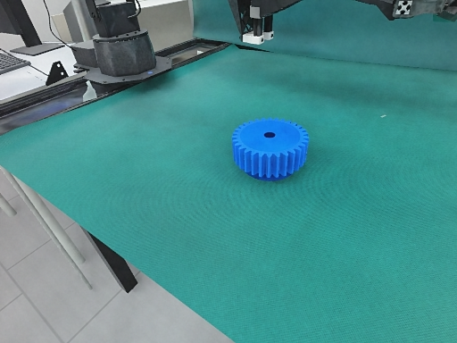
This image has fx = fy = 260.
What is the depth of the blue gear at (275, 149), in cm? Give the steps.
Physical size ≈ 8.9 cm
Edge pixels: (233, 149), (306, 149)
Apparent size = 306 - 233 = 73 px
Distance from the camera = focal length * physical size / apparent size = 260 * 8.9 / 73 = 31.7 cm
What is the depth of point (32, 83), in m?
0.779
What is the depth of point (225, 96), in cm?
55.5
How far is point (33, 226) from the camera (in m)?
1.295
